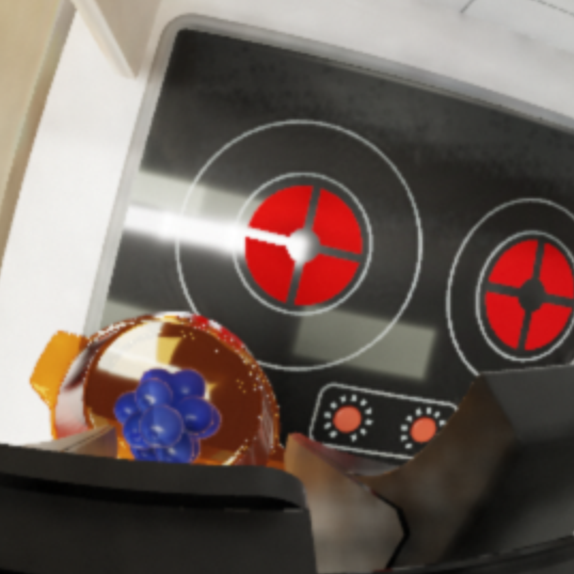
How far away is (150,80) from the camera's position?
0.729 ft

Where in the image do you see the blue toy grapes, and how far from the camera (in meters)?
(158, 406), 0.204 meters

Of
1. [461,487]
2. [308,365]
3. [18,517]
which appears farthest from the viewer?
[308,365]

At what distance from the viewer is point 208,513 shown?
0.132 feet

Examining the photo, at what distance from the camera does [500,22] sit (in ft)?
0.788

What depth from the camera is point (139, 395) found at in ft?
0.680

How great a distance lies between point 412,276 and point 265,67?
0.113 m

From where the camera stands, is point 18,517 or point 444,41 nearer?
point 18,517

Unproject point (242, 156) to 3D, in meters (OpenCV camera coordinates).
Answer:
(-0.019, -0.055, 0.229)

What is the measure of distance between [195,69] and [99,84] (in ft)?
0.147

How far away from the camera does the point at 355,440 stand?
243mm

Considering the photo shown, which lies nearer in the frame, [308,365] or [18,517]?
[18,517]

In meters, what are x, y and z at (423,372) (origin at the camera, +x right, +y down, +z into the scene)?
(0.062, 0.040, 0.244)

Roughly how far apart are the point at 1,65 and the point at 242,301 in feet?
0.458

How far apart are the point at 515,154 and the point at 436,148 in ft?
0.138

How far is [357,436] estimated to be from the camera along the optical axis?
0.797 feet

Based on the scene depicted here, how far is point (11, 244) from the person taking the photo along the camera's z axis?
22.4 centimetres

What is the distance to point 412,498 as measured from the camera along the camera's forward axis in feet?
0.235
